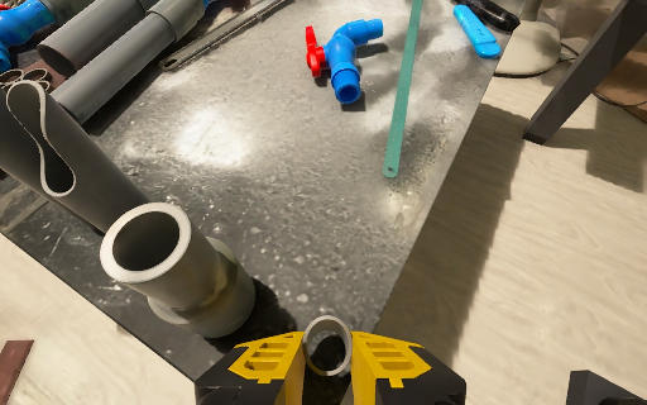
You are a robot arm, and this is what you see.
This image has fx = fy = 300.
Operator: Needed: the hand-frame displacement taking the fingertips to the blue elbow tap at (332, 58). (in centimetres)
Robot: 0.6 cm to the right, 16.8 cm up and 14.5 cm forward to get there.
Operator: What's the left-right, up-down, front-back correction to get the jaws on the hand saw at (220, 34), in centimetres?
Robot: 10.7 cm to the left, 20.5 cm up and 20.2 cm forward to get there.
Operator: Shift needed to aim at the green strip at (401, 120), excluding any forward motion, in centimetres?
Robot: Correction is 6.2 cm to the right and 11.5 cm up.
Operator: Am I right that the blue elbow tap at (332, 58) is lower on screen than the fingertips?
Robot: No.
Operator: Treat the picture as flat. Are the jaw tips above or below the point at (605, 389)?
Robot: The jaw tips appear above the point at (605, 389) in the picture.
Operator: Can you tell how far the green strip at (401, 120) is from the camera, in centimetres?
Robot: I'd estimate 24.8 cm.
